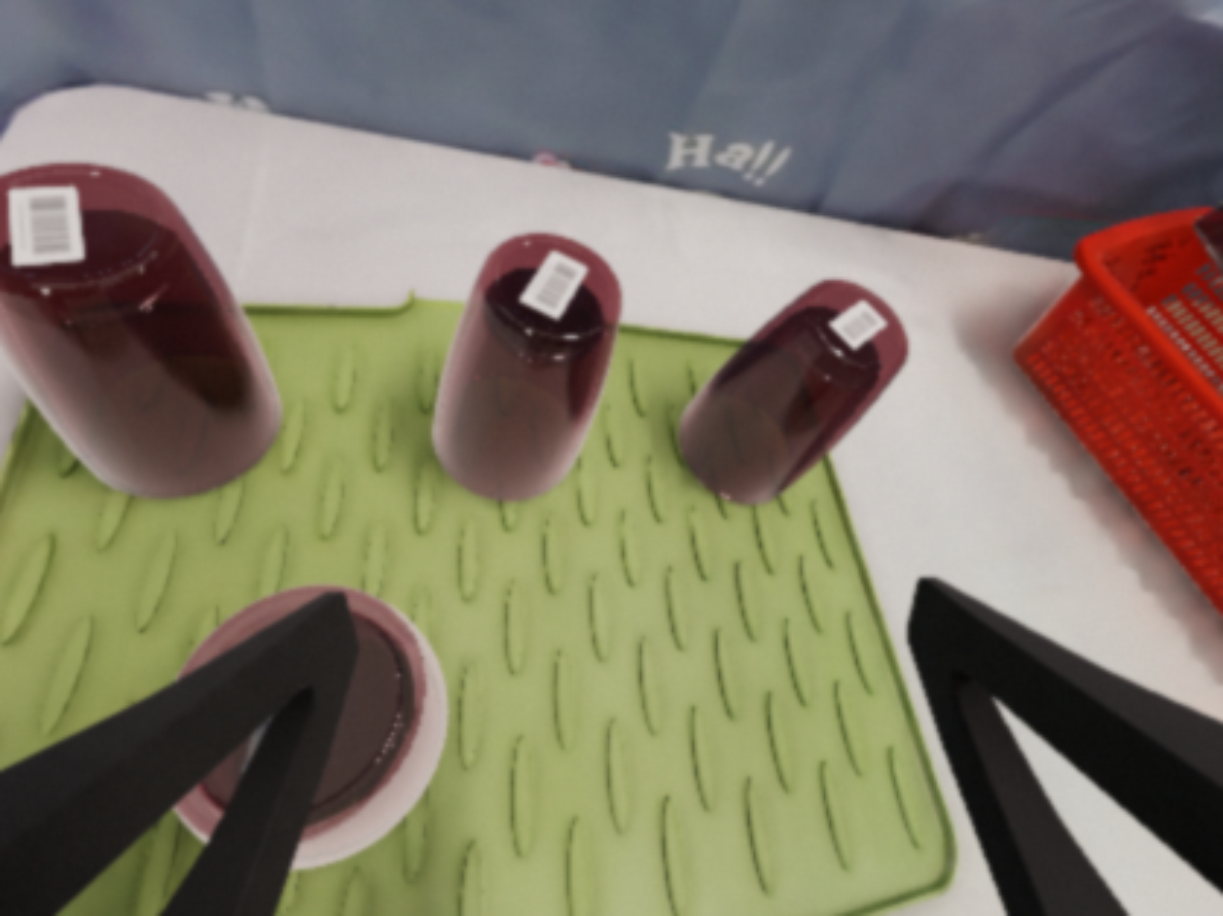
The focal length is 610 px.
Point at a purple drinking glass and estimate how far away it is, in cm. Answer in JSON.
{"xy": [161, 348], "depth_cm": 19.7}
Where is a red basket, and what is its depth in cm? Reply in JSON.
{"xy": [1180, 479], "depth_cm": 42.3}
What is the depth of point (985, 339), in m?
0.519
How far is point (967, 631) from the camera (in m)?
0.090
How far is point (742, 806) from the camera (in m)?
0.272
